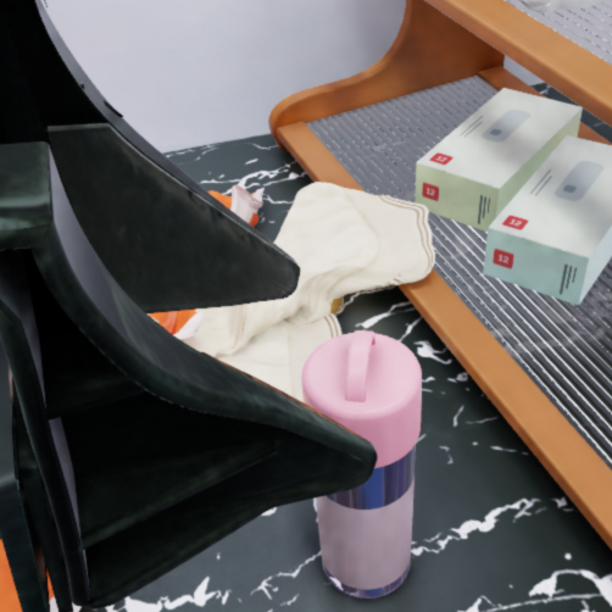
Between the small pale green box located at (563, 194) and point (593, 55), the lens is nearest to point (593, 55).
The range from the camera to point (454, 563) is 35.9 centimeters.
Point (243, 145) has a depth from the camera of 64.3 centimeters.
